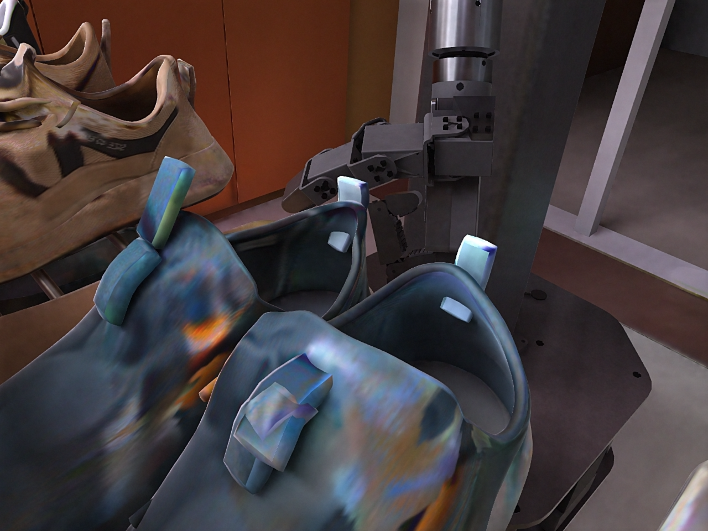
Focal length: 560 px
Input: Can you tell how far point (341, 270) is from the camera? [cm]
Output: 30.6
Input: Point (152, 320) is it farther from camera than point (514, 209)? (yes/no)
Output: no
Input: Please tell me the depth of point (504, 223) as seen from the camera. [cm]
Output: 65.2
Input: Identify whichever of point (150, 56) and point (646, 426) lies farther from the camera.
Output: point (150, 56)
